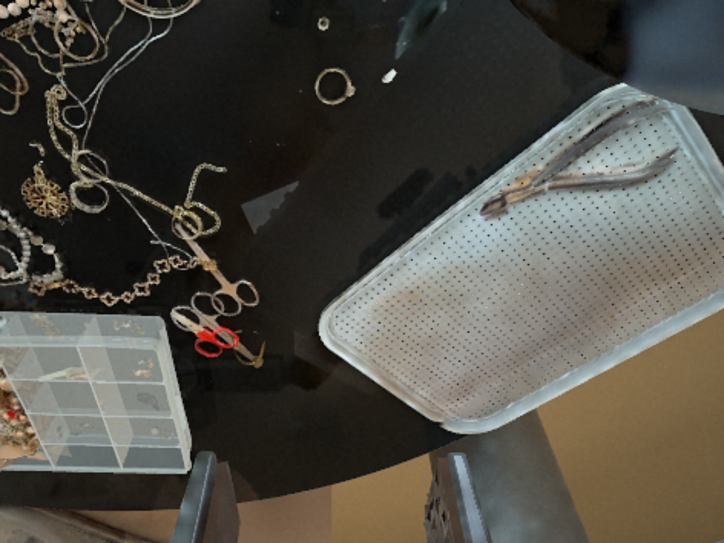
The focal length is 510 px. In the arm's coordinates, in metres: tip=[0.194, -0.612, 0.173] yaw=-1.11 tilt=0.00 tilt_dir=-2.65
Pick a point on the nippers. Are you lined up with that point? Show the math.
Nippers: at (551, 174)
Going straight down, the gripper lands at: (331, 105)
Gap right in the picture ≈ 0.152 m
Gap up in the picture ≈ -0.044 m
Picture right, in the arm's axes = (cos(yaw), sin(yaw)) = (cos(-1.11), sin(-1.11)) = (0.445, -0.896)
Picture up, in the arm's axes = (-sin(yaw), cos(yaw)) = (0.896, 0.445)
Move = gap right × picture right + gap up × picture up = 0.152 × (0.445, -0.896) + (-0.044) × (0.896, 0.445) = (0.028, -0.156) m
Target = tip + move = (0.194, -0.612) + (0.028, -0.156) = (0.222, -0.768) m
Length of the move = √(0.028² + (-0.156)²) = 0.158 m
Lined up (within 0.02 m)? 0.158 ≥ 0.02, so no
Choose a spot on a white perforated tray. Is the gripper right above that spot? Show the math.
White perforated tray: at (698, 171)
Going straight down, the gripper lands at: (331, 105)
Gap right in the picture ≈ 0.257 m
Gap up in the picture ≈ -0.044 m
Picture right, in the arm's axes = (cos(yaw), sin(yaw)) = (cos(-1.11), sin(-1.11)) = (0.445, -0.896)
Picture up, in the arm's axes = (-sin(yaw), cos(yaw)) = (0.896, 0.445)
Move = gap right × picture right + gap up × picture up = 0.257 × (0.445, -0.896) + (-0.044) × (0.896, 0.445) = (0.075, -0.250) m
Target = tip + move = (0.194, -0.612) + (0.075, -0.250) = (0.269, -0.862) m
Length of the move = √(0.075² + (-0.250)²) = 0.261 m
Lined up (within 0.02 m)? 0.261 ≥ 0.02, so no
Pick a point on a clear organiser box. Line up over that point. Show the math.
Clear organiser box: at (132, 405)
Going straight down, the gripper lands at: (331, 105)
Gap right in the picture ≈ -0.182 m
Gap up in the picture ≈ -0.259 m
Picture right, in the arm's axes = (cos(yaw), sin(yaw)) = (cos(-1.11), sin(-1.11)) = (0.445, -0.896)
Picture up, in the arm's axes = (-sin(yaw), cos(yaw)) = (0.896, 0.445)
Move = gap right × picture right + gap up × picture up = -0.182 × (0.445, -0.896) + (-0.259) × (0.896, 0.445) = (-0.313, 0.048) m
Target = tip + move = (0.194, -0.612) + (-0.313, 0.048) = (-0.119, -0.564) m
Length of the move = √((-0.313)² + 0.048²) = 0.317 m
Already lined up (within 0.02 m)? 0.317 ≥ 0.02, so no
